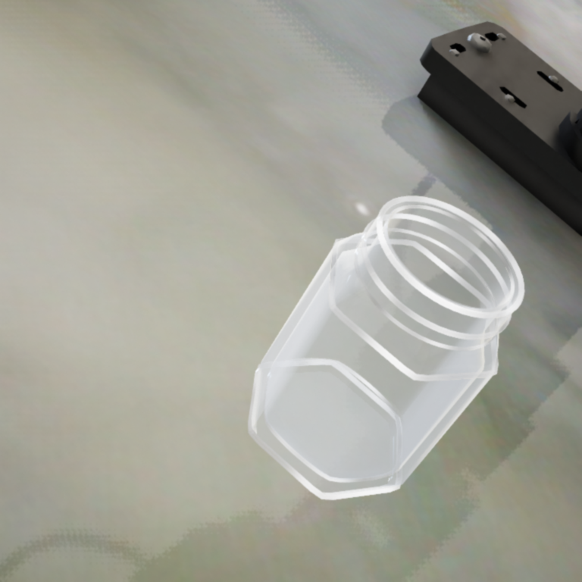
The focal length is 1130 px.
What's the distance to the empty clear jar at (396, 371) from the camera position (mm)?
around 286 millimetres
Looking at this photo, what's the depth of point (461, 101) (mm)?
around 505 millimetres
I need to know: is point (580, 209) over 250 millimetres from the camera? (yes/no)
yes
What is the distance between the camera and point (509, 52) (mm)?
around 536 millimetres
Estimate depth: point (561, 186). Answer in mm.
around 490 millimetres
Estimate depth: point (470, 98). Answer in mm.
around 499 millimetres
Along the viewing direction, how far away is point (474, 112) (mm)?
around 503 millimetres
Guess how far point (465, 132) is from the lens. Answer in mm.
around 509 millimetres
